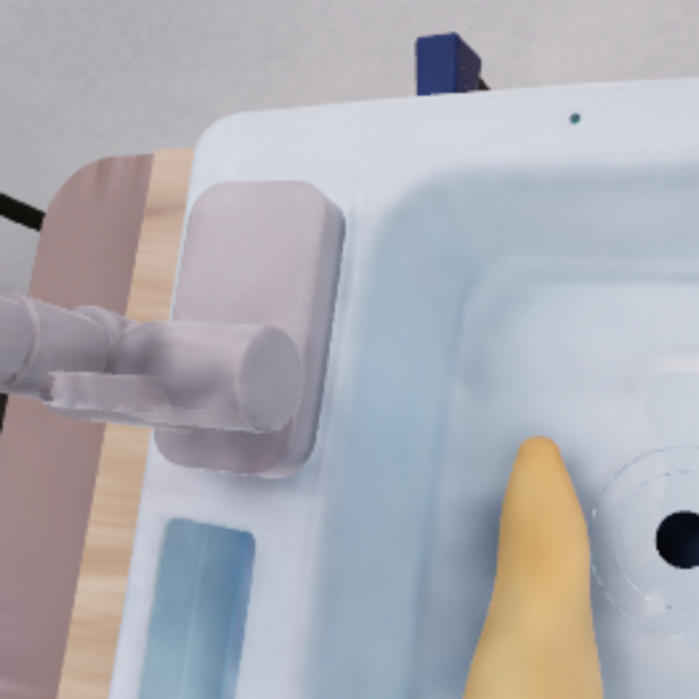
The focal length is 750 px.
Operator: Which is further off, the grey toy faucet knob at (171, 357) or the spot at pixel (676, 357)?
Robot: the spot at pixel (676, 357)
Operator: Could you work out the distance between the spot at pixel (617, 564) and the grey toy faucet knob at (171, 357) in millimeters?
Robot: 146mm
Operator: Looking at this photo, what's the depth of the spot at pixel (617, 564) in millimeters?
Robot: 224mm
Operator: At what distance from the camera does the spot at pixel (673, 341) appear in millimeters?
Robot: 230mm
